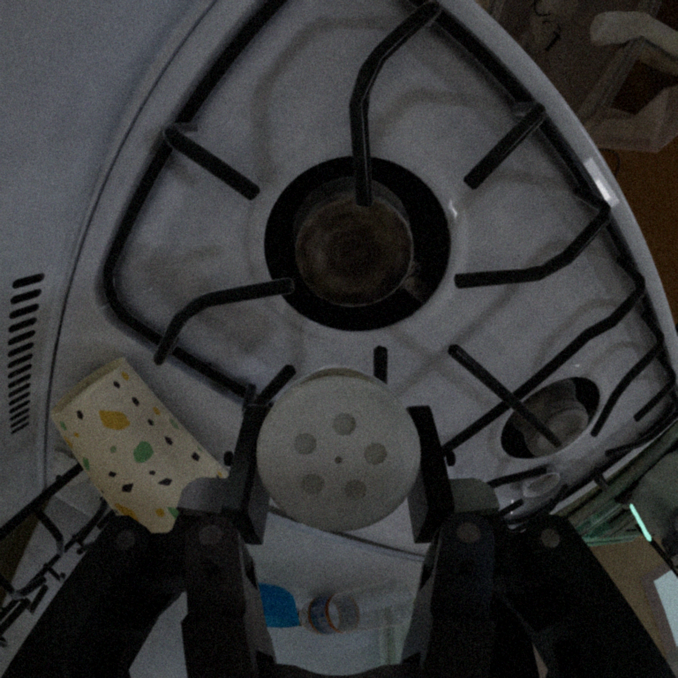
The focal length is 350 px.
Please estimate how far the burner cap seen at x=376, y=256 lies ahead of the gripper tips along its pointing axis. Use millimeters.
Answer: 90 mm
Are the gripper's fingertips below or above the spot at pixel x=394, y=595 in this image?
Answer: above
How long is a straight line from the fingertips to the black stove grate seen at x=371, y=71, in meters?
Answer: 0.119 m
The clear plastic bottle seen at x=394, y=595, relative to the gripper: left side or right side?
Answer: right
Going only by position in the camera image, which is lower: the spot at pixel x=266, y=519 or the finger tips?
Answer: the spot at pixel x=266, y=519
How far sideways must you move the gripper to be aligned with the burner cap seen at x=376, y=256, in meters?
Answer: right 0.019 m
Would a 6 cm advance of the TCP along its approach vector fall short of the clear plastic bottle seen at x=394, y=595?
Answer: no
